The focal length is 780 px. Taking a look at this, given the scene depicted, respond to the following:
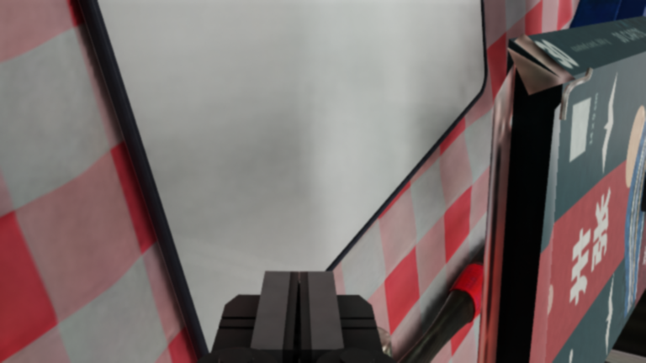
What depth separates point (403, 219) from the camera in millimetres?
456

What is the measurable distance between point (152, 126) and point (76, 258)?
5.0 cm

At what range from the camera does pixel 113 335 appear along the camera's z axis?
26.5 centimetres

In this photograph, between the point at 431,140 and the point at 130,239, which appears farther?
the point at 431,140

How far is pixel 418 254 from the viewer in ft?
1.59

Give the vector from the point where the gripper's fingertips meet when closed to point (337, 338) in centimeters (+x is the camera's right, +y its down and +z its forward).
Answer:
(0.7, -0.4, -2.8)

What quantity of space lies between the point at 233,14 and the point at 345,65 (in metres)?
0.09

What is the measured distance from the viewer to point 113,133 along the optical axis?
256 mm

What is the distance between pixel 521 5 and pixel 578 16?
0.15m

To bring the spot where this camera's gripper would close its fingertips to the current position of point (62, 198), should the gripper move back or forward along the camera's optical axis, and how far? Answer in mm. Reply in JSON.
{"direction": "forward", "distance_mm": 86}

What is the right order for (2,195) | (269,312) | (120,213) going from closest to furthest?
(269,312), (2,195), (120,213)

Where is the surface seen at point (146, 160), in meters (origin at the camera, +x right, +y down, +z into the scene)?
(-0.059, -0.007, 0.261)

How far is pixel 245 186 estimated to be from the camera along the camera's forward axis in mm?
312

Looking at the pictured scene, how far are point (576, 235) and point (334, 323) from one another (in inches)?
3.54

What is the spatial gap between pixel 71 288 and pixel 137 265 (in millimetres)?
31

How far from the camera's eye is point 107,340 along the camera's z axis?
0.863ft

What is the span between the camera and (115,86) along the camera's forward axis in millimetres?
245

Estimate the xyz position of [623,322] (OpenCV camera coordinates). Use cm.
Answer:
(10.5, 4.9, 27.2)

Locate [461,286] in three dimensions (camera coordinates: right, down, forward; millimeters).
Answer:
(93, 71, 523)

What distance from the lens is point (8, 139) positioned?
0.22 metres

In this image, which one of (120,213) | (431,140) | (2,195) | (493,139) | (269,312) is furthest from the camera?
(431,140)

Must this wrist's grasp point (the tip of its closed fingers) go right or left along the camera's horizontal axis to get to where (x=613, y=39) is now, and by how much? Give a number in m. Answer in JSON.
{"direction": "right", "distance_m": 0.088}

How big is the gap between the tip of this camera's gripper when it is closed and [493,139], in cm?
5.5

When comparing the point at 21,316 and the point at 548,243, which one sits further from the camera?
the point at 21,316

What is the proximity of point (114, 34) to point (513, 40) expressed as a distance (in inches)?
5.08

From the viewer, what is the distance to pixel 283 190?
0.34 m

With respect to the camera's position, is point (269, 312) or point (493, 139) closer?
point (269, 312)
